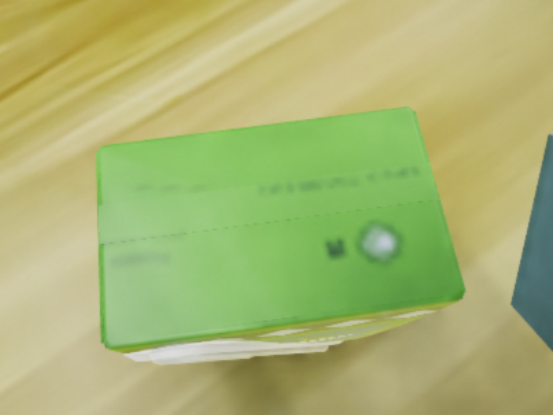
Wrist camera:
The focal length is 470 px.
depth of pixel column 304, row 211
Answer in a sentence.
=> The camera sees pixel column 304, row 211 at a depth of 8.7 centimeters.
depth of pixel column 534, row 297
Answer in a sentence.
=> Pixel column 534, row 297 lies at roughly 7.2 centimeters from the camera.
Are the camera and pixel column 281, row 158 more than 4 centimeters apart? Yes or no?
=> Yes.
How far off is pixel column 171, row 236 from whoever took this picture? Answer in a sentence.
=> The camera depth at pixel column 171, row 236 is 8.5 centimeters.
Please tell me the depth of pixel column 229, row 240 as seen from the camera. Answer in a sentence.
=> In camera coordinates, pixel column 229, row 240 has a depth of 8.5 centimeters.
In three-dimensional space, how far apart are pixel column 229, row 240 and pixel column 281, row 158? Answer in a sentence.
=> The distance separating pixel column 229, row 240 and pixel column 281, row 158 is roughly 1.9 centimeters.
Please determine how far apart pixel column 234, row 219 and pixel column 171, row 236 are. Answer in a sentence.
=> Pixel column 171, row 236 lies at a distance from pixel column 234, row 219 of about 1.2 centimeters.
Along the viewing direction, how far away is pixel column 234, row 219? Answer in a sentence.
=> The estimated depth of pixel column 234, row 219 from the camera is 8.6 centimeters.
